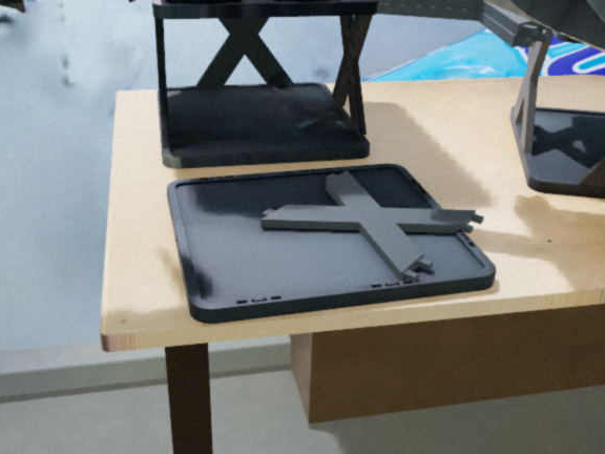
Tell me how far it is between the point at 491,71 and the tall black shoe rack located at 197,116. Roughly is fine.

0.59 m

Tell me how far it is between the point at 210,133 and the dark tray located at 250,285. Roughly is fine.

0.35 m

Tell me how far it is between the point at 407,64 and the point at 347,27. Roughly is fine.

0.49 m

Tell me how far it is between the point at 224,19 and the point at 312,112. Roughly is fine.

0.19 m

Is the dark tray located at 250,285 less than 0.2 m from the camera? Return a boolean.

False

The tall black shoe rack located at 197,116 — depth? Roughly is fine.

0.94 m

